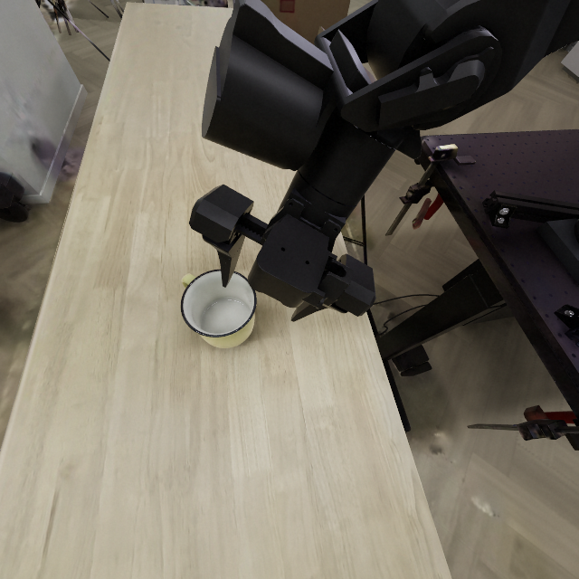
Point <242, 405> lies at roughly 35 cm from the camera.
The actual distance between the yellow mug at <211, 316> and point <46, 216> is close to 147 cm.
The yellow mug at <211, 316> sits 40 cm from the camera.
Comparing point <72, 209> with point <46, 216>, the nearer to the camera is point <72, 209>.
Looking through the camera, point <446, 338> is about 118 cm away.
